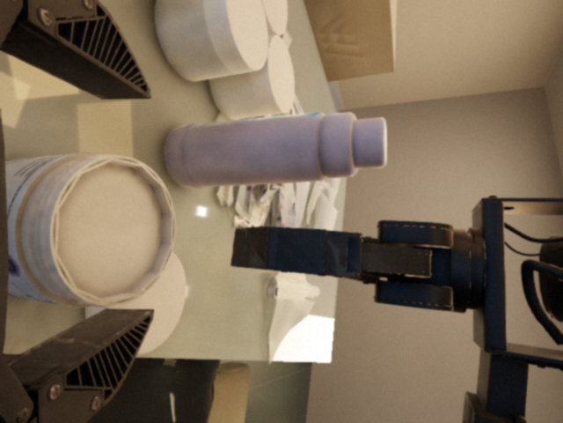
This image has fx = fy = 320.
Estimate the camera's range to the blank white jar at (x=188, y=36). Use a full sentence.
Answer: Relative to the camera, the blank white jar at (x=188, y=36) sits at a depth of 13.4 inches.
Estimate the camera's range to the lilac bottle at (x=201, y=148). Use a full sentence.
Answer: Relative to the camera, the lilac bottle at (x=201, y=148) sits at a depth of 13.4 inches.
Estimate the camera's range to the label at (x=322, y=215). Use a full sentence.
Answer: Relative to the camera, the label at (x=322, y=215) sits at a depth of 36.1 inches.
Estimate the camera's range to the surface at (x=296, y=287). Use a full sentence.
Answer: Relative to the camera, the surface at (x=296, y=287) sits at a depth of 26.7 inches.
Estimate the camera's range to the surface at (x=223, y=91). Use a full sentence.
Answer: Relative to the camera, the surface at (x=223, y=91) sits at a depth of 17.3 inches.
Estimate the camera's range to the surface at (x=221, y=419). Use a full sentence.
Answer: Relative to the camera, the surface at (x=221, y=419) sits at a depth of 38.0 inches.
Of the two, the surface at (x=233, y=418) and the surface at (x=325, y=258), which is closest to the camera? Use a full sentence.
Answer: Looking at the surface at (x=233, y=418) and the surface at (x=325, y=258), the camera sits closer to the surface at (x=325, y=258).
